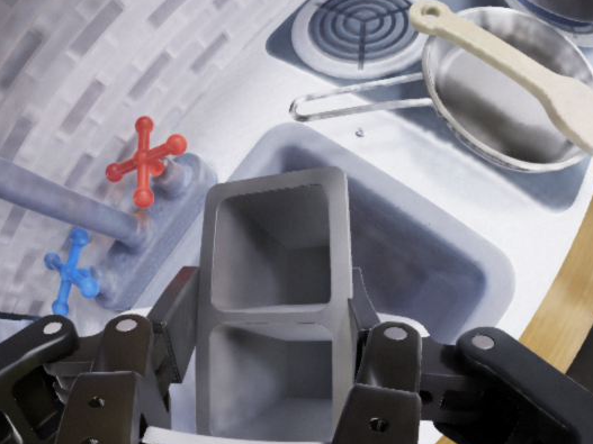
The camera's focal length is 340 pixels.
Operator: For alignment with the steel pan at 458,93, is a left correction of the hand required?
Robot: no
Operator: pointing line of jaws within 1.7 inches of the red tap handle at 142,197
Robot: no
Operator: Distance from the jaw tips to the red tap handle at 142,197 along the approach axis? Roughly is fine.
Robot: The red tap handle at 142,197: 2 inches.
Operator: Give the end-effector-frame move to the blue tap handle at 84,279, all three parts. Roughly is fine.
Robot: 5 inches left, 1 inch down and 2 inches forward.
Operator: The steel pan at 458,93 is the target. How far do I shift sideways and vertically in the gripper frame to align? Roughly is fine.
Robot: The alignment correction needed for the steel pan at 458,93 in the gripper frame is 4 inches right and 3 inches up.
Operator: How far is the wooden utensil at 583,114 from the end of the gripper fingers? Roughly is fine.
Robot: Roughly 7 inches.
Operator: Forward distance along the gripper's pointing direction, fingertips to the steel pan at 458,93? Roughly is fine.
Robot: 4 inches ahead.
